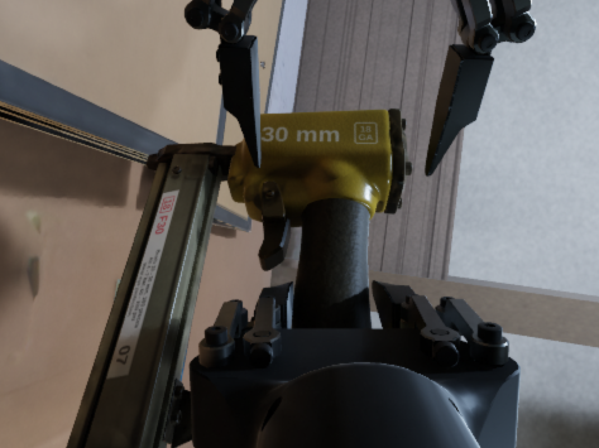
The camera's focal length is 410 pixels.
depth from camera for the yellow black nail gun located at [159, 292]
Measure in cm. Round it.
21 centimeters.

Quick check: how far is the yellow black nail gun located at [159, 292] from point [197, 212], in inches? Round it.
2 inches.

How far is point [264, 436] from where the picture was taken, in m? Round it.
0.08 meters.

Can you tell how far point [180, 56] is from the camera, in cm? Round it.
33 centimeters.

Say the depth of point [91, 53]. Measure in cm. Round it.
24 centimeters.

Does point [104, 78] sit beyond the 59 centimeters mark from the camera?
No.

